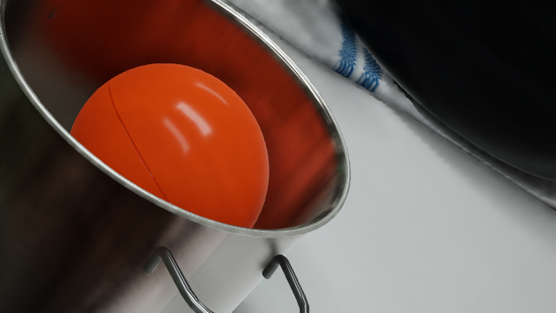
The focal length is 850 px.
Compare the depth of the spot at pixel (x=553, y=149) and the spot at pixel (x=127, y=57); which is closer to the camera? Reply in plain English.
The spot at pixel (x=553, y=149) and the spot at pixel (x=127, y=57) differ in depth, and the closer of them is the spot at pixel (x=127, y=57).
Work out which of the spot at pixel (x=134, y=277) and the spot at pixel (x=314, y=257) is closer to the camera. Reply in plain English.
The spot at pixel (x=134, y=277) and the spot at pixel (x=314, y=257) differ in depth, and the closer of them is the spot at pixel (x=134, y=277).
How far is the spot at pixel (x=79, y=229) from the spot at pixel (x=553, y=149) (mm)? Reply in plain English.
Going straight from the spot at pixel (x=79, y=229) to the spot at pixel (x=553, y=149) covers 298 mm.
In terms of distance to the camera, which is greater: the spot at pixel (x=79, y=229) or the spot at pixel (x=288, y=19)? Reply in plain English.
Measured from the camera, the farther of the spot at pixel (x=79, y=229) and the spot at pixel (x=288, y=19) is the spot at pixel (x=288, y=19).
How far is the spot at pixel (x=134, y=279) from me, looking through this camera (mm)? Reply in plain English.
The distance from the camera to the spot at pixel (x=134, y=279) is 178 mm.
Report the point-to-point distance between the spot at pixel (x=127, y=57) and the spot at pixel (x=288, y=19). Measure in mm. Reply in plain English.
The actual distance between the spot at pixel (x=127, y=57) and the spot at pixel (x=288, y=19) is close to 167 mm.
